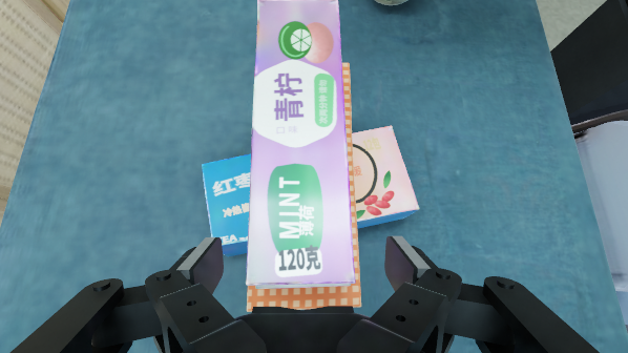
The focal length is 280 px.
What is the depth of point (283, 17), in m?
0.186
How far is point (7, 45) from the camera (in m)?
0.678
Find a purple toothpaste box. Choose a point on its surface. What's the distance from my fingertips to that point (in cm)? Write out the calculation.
Where the fingertips would meet: pixel (303, 249), depth ≈ 15.4 cm
Purple toothpaste box: pixel (309, 56), depth ≈ 17.7 cm
Ahead = object depth - fingertip depth = 17.7 - 15.4 = 2.3 cm
Right of the fingertips ≈ 0.3 cm
Down from the fingertips ≈ -11.6 cm
Total distance = √(ahead² + right² + down²) = √(2.3² + 0.3² + (-11.6)²) = 11.8 cm
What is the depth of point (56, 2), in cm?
76.8
